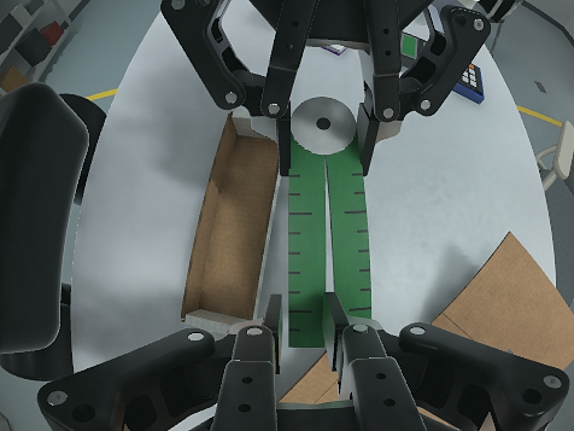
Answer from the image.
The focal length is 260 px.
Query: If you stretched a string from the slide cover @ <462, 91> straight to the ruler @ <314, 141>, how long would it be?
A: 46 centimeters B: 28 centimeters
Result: B
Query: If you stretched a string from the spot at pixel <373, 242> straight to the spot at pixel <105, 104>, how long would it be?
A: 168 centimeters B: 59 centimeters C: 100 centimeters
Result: A
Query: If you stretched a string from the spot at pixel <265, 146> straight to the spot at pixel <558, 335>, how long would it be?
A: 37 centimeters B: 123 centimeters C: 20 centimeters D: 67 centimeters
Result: A
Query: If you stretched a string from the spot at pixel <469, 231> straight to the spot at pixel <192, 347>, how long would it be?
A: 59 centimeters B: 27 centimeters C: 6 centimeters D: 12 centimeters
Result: B
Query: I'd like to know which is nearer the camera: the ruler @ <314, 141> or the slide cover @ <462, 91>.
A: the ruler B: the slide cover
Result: A
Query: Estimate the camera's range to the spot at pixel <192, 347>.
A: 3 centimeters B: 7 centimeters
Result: B
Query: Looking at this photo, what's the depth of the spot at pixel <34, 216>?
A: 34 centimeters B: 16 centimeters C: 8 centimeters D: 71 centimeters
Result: B
